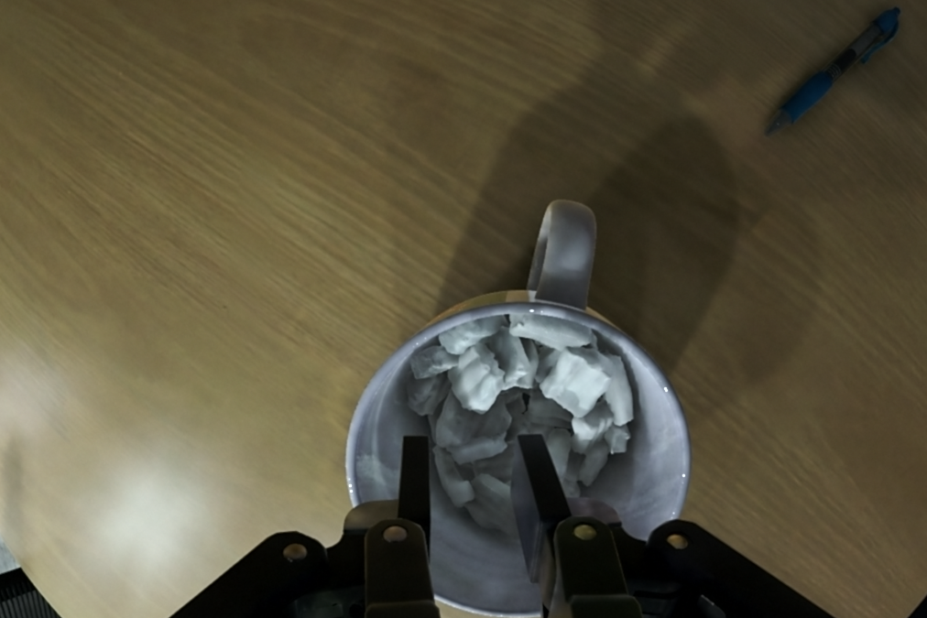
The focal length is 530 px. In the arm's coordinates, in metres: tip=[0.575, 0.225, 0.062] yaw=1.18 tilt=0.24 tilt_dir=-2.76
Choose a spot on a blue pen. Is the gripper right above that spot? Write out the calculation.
Blue pen: pixel (800, 106)
Spot straight below the gripper: (485, 399)
Offset right in the image ≈ 0.153 m
Offset up in the image ≈ 0.137 m
Image right, in the arm's axes = (cos(yaw), sin(yaw)) = (cos(1.18), sin(1.18)) = (0.381, 0.925)
Image up, in the arm's axes = (-sin(yaw), cos(yaw)) = (-0.925, 0.381)
Move = offset right × image right + offset up × image up = 0.153 × (0.381, 0.925) + 0.137 × (-0.925, 0.381) = (-0.068, 0.194) m
Goal = tip + move = (0.575, 0.225) + (-0.068, 0.194) = (0.507, 0.419) m
Length of the move = √((-0.068)² + 0.194²) = 0.206 m
Lined up (within 0.02 m)? 0.206 ≥ 0.02, so no
